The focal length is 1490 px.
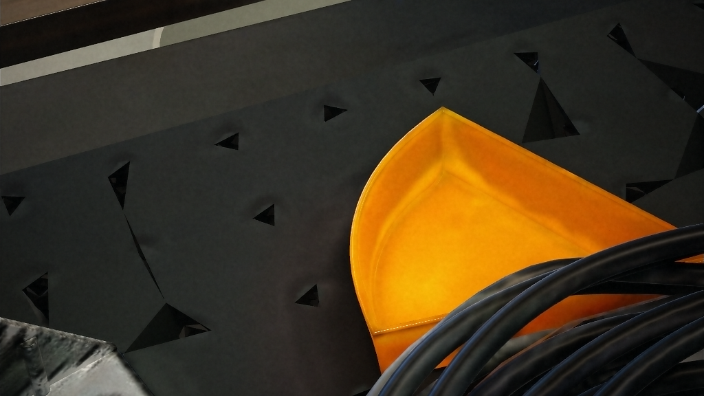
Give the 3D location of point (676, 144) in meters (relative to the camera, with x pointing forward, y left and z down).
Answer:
(0.339, -0.074, -0.012)

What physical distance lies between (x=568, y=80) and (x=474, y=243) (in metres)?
0.06

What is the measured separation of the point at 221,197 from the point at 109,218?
0.03m

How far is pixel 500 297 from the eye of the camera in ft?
0.84

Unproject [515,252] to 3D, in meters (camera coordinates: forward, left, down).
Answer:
(0.314, -0.034, 0.011)

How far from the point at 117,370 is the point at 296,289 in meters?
0.04

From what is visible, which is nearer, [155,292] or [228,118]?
[155,292]

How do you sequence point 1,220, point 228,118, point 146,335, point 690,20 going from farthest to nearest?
1. point 690,20
2. point 228,118
3. point 1,220
4. point 146,335

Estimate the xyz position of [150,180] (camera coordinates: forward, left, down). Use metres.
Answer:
(0.333, 0.045, -0.004)

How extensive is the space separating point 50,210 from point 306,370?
0.238ft

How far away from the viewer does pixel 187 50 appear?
0.38m

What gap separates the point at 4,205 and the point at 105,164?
0.080 feet

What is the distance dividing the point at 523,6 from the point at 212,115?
0.09 metres

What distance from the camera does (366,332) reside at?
30.2 centimetres

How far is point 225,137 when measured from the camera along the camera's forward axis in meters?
0.34

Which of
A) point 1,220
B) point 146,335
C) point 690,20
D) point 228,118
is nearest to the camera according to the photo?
point 146,335

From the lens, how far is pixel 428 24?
390 mm

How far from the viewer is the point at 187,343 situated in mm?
300

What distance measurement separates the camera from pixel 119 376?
285 millimetres

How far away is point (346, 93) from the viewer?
0.35 metres

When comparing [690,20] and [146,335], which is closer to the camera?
[146,335]

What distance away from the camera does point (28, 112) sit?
1.200ft
